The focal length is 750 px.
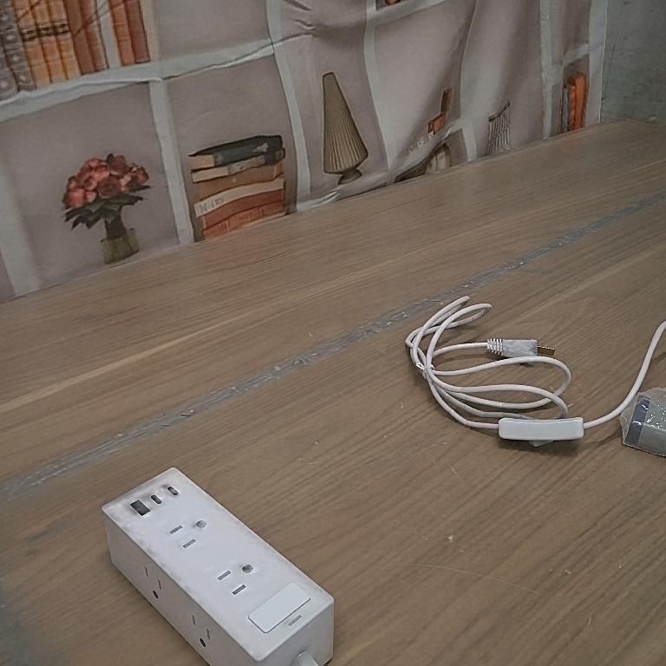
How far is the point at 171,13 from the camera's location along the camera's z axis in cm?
74.4

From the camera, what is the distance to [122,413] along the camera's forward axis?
23.46 inches

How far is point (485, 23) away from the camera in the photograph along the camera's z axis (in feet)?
3.635

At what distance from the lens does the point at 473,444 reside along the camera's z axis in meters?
0.568

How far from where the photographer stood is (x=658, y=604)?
0.443 m

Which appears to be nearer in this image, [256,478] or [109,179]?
[256,478]

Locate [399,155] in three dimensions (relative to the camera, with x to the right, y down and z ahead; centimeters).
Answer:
(9.1, -24.3, 103.4)

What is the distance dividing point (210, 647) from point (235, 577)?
0.037 meters

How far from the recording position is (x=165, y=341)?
69.0cm

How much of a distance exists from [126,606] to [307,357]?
28.6 centimetres

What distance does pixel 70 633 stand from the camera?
0.422 metres

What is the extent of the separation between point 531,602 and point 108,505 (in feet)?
0.835

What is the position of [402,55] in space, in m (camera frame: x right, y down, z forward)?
(0.092, -0.367, 0.999)

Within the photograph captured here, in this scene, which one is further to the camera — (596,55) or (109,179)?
(596,55)

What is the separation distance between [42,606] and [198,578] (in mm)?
110

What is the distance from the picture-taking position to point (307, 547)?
1.568ft

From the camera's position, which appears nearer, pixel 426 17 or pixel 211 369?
pixel 211 369
